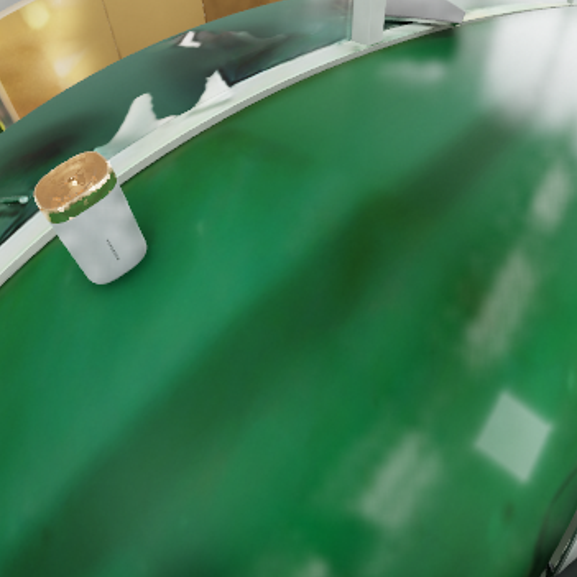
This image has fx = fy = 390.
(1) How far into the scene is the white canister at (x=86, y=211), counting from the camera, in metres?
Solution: 0.200 m
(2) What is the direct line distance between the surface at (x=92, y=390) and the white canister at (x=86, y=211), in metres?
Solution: 0.105 m
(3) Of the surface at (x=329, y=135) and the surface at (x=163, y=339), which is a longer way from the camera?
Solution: the surface at (x=329, y=135)
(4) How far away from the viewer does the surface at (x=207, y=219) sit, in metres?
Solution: 0.279 m
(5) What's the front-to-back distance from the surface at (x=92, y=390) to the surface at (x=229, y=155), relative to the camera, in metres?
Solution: 0.120 m
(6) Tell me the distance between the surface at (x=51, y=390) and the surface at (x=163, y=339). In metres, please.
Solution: 0.080 m
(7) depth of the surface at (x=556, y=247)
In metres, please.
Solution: 0.266 m
